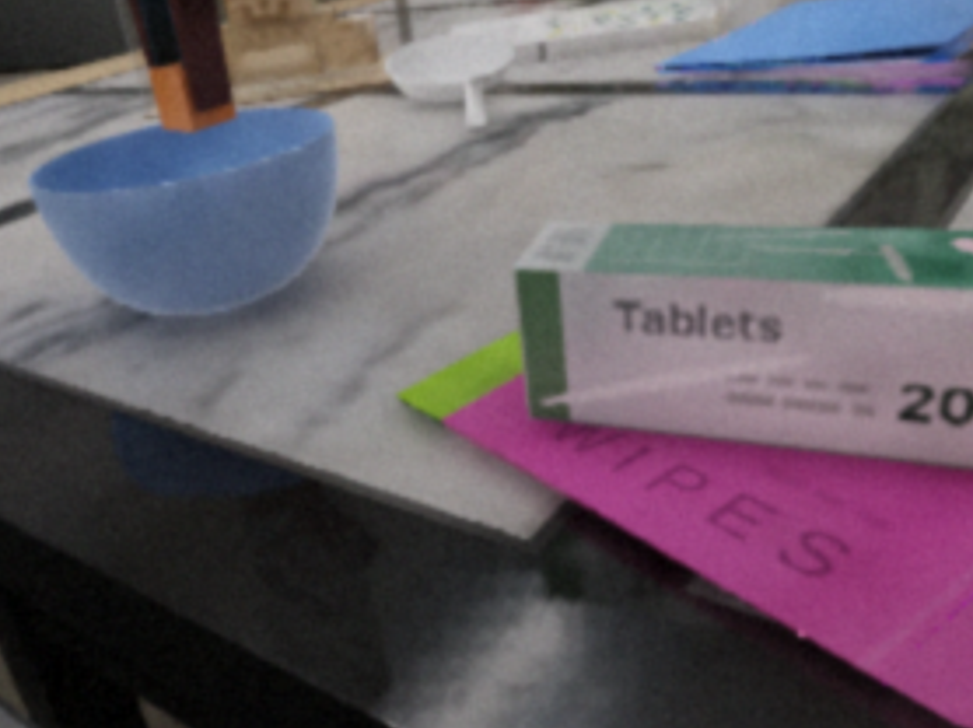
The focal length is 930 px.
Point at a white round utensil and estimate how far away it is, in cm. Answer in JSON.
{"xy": [477, 64], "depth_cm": 88.0}
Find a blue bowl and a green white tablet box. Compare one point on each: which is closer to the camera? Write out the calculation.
Blue bowl: at (211, 211), depth ≈ 39.3 cm
Green white tablet box: at (925, 369), depth ≈ 24.3 cm
Depths: 24.3 < 39.3
Closer: green white tablet box
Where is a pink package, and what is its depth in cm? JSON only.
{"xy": [950, 540], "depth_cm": 23.0}
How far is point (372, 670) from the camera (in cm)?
22.9
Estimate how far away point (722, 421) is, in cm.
27.6
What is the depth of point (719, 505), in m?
0.25
